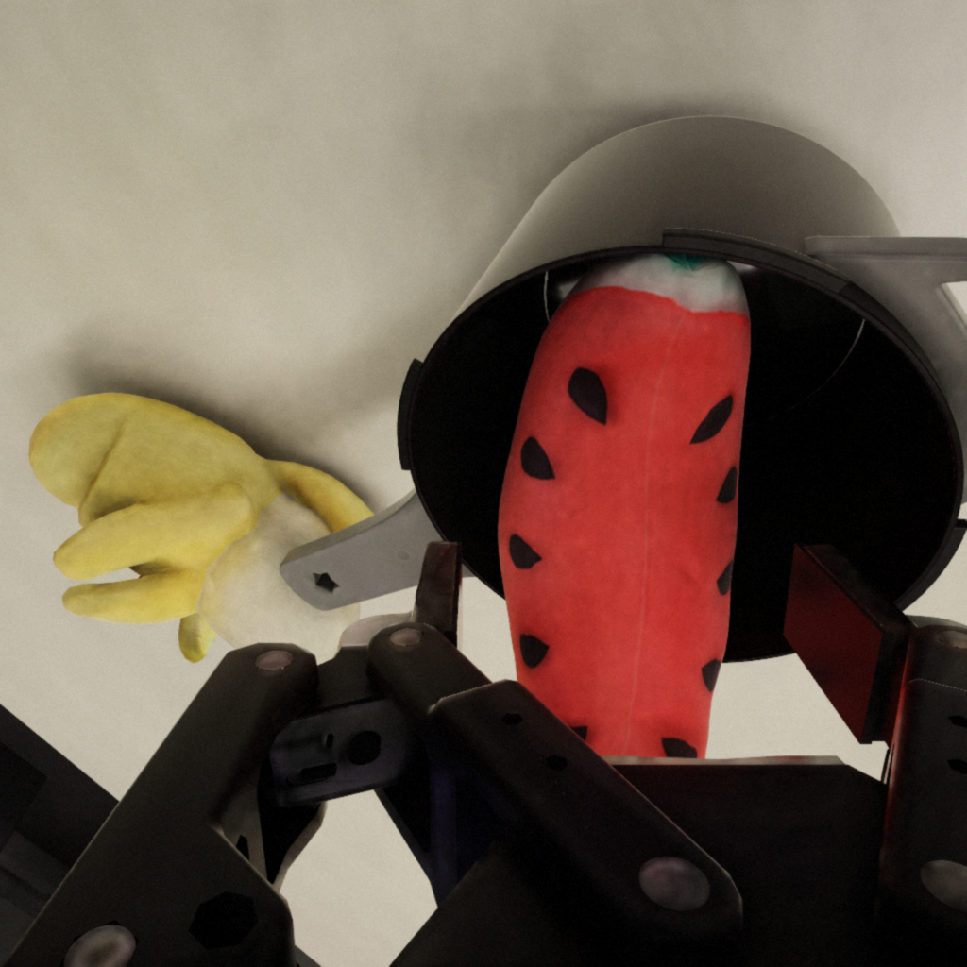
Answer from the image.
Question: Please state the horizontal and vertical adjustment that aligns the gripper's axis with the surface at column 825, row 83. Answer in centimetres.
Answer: 5.4 cm right and 10.1 cm up.

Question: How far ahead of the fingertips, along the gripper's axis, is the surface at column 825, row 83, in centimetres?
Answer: 6.0 cm.

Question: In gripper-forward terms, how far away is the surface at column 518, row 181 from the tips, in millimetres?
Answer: 80 mm.

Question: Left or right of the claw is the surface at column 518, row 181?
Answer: Left.

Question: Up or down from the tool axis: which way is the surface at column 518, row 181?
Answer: Up.

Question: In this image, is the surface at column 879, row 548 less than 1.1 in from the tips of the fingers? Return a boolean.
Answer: False

